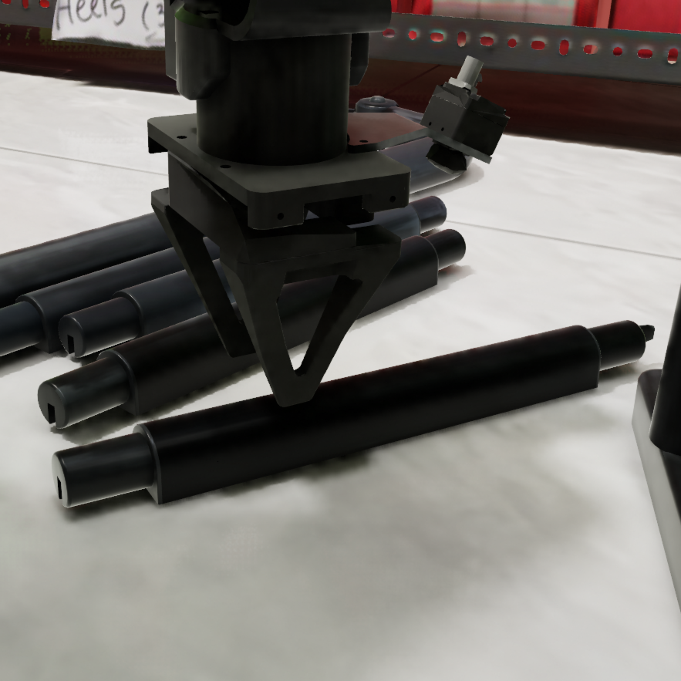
Operator: How far back from the lens is the point at (634, 509) (meters)?
Robot: 0.424 metres
Operator: Does the black support pole @ (277, 431) lie beyond 0.3 metres of the camera?
Robot: Yes
Operator: Figure out whether the metal shelving rack @ (598, 69) or the point at (439, 252) is nearer the camera.
Robot: The point at (439, 252)
Operator: Checking: how far is the point at (399, 99) from my camera right now (meters)?
Robot: 1.090 metres
Operator: Less than 0.7 metres from the camera: is that where the point at (126, 99) is?
Robot: No
